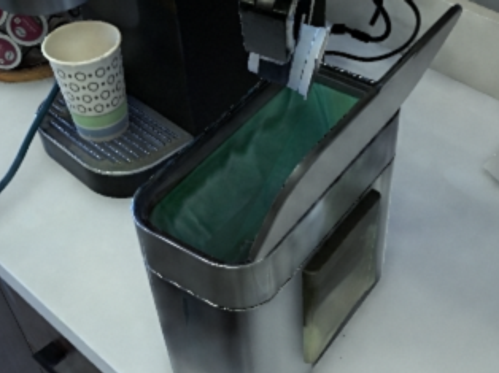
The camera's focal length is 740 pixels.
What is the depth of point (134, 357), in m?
0.71
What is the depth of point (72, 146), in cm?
85.6
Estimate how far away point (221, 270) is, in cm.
50.2
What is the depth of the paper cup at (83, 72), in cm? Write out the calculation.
Real size ≈ 13.2 cm
Edge pixels: (79, 20), (90, 139)
Size in pixels = √((90 - 79)² + (139 - 20)²) = 120 px
Distance from the camera = focal length × real size / size in pixels = 740 × 13.2 / 120 = 81.4 cm
